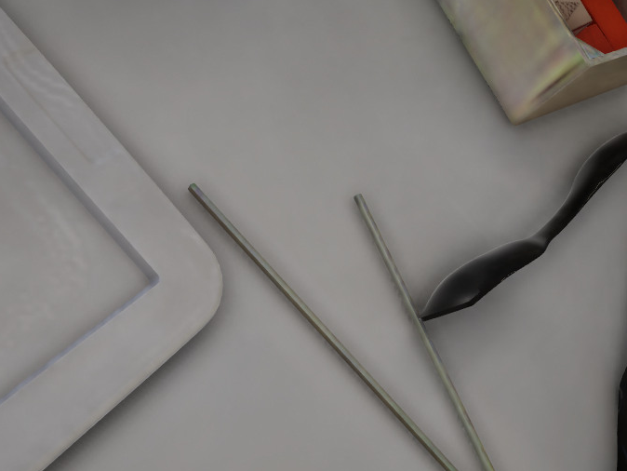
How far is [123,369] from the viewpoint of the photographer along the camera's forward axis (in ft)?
0.903

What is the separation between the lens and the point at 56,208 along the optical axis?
295mm

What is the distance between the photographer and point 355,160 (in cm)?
38.7

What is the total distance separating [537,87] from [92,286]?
10.99 inches

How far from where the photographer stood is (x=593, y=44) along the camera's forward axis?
1.527 feet

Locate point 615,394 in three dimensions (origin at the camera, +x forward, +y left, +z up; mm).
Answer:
(402, -166, -87)

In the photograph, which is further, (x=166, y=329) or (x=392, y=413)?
(x=392, y=413)

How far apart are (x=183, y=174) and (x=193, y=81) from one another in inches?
2.08

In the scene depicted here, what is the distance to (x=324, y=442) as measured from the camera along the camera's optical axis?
316mm

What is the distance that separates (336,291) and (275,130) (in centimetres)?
8.8

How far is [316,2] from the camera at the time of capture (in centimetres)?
42.1

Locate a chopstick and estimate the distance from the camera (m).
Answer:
[463, 418], 0.348 m

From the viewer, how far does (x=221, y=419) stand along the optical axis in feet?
0.986

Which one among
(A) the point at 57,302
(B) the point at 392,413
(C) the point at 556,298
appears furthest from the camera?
(C) the point at 556,298

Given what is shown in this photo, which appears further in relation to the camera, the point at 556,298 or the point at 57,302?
the point at 556,298

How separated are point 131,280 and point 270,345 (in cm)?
6.8

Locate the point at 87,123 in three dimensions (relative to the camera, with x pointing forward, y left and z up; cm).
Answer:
(31.1, 9.6, 4.7)

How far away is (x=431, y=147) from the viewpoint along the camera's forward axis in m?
0.415
